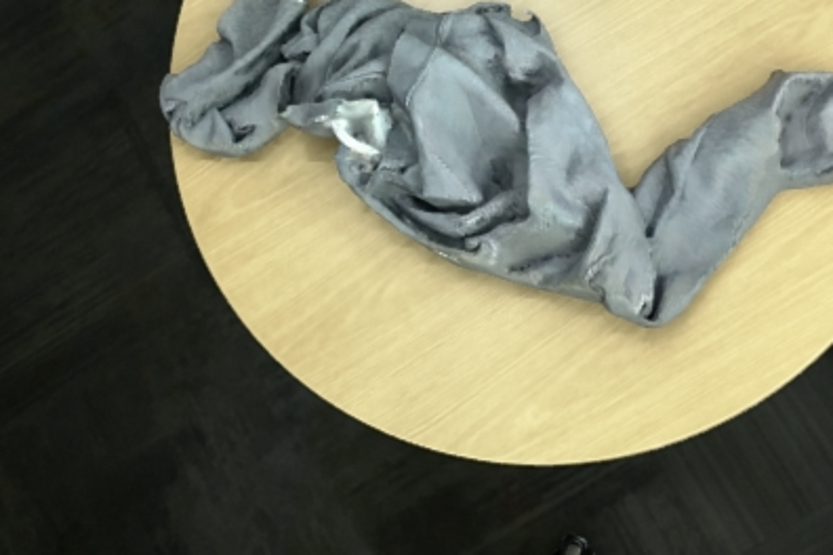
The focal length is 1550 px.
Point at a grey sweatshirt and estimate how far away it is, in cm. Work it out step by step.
Position in the image: (430, 95)
Edges: (164, 77), (767, 206)
Apparent size = sqrt((767 - 164)**2 + (206 - 77)**2) = 617 px
Physical size ~ 71.9 cm
Distance from the camera = focal length * physical size / apparent size = 1550 * 71.9 / 617 = 180.6 cm
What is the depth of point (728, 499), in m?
2.37
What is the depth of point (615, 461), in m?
2.42
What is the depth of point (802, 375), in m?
2.39
